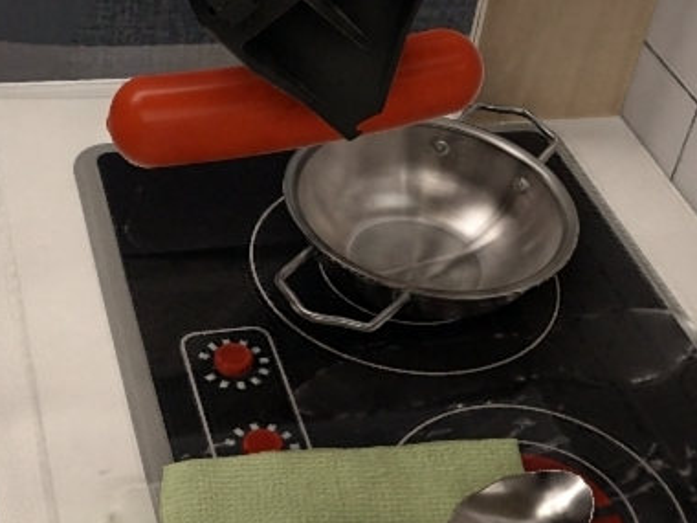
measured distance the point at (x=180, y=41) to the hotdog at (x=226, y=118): 262mm.
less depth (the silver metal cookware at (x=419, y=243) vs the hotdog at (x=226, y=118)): The hotdog.
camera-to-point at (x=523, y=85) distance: 543mm.
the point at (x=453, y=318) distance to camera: 427mm.
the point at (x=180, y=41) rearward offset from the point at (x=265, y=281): 181mm.
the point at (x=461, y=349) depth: 433mm.
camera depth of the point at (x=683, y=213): 520mm.
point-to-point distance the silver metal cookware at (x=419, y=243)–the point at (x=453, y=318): 50mm.
